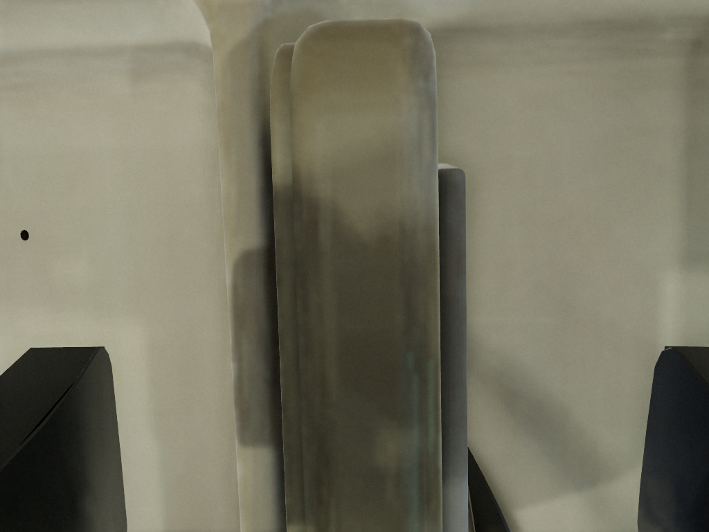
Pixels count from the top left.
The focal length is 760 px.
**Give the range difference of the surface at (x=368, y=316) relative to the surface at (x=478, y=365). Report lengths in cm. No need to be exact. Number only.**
-6

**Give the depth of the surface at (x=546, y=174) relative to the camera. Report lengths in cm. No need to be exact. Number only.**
12

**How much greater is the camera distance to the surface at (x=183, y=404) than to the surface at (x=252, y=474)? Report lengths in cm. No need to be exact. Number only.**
5

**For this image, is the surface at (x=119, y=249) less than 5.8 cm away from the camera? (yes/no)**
No.

